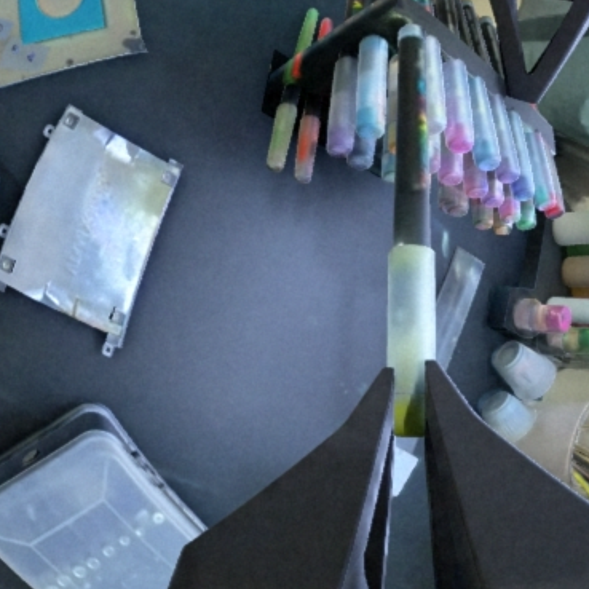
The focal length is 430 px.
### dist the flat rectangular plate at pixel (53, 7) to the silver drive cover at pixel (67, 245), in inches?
5.0

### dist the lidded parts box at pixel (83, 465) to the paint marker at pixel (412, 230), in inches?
6.7

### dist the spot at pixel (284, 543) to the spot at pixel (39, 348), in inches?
8.0

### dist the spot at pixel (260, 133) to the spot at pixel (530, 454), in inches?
14.2

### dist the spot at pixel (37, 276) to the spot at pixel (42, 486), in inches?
3.8

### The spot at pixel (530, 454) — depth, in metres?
0.345

